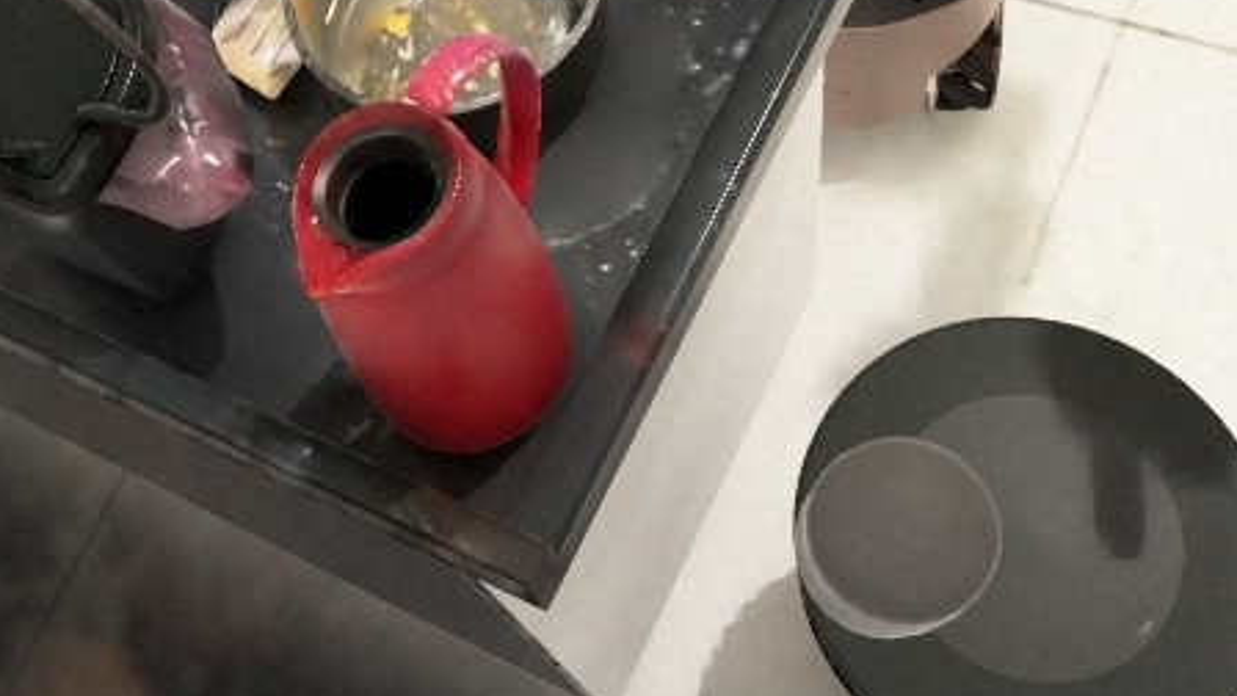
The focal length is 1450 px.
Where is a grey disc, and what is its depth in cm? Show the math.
Location: (920, 562)
Edge pixels: (805, 582), (988, 491)
Size in the image = √((988 − 805)² + (582 − 491)²) = 204 px
Real size ≈ 6.5 cm
Depth = focal length × real size / size in the image = 1450 × 6.5 / 204 = 46.2 cm
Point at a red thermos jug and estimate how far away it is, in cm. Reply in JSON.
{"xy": [382, 222], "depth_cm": 68.3}
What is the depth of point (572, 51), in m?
0.790
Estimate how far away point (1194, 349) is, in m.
1.475
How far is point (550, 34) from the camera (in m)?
0.865
